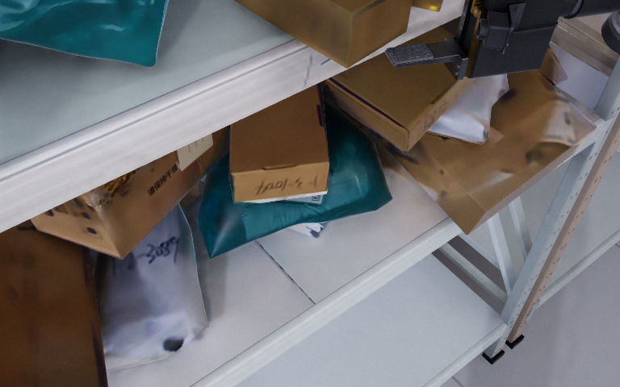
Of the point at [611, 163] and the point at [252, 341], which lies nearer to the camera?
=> The point at [252, 341], I think.
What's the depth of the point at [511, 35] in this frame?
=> Roughly 628 millimeters.
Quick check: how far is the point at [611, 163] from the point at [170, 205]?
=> approx 1808 millimeters
